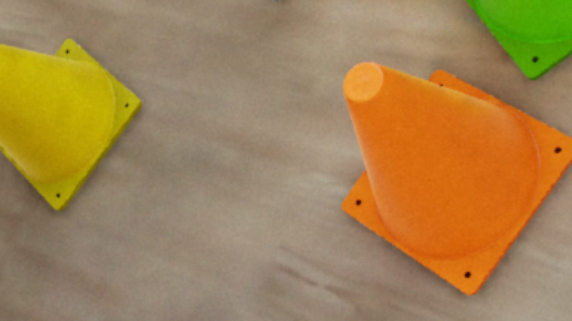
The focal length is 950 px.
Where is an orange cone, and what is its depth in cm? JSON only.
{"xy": [443, 187], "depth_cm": 61.0}
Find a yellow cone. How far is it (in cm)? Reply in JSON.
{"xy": [43, 98], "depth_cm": 82.3}
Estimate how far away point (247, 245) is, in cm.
77.1
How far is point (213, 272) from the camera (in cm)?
78.1
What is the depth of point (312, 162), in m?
0.759
